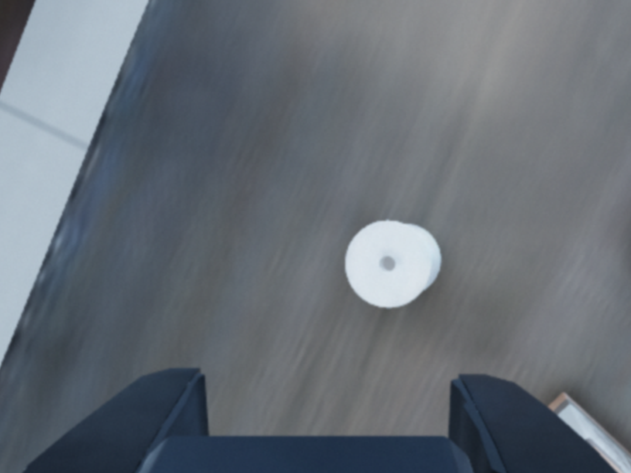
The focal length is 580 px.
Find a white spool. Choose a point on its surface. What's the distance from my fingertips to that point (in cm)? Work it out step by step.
Where the fingertips would meet: at (328, 414), depth: about 12.1 cm
White spool: at (401, 261), depth: about 19.3 cm
Ahead = object depth - fingertip depth = 19.3 - 12.1 = 7.2 cm
Right of the fingertips: about 2.1 cm
Down from the fingertips: about -2.9 cm
Distance = sqrt(ahead^2 + right^2 + down^2) = sqrt(7.2^2 + 2.1^2 + (-2.9)^2) = 8.0 cm
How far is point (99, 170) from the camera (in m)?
0.273
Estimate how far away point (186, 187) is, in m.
0.263
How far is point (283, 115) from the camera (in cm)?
25.4
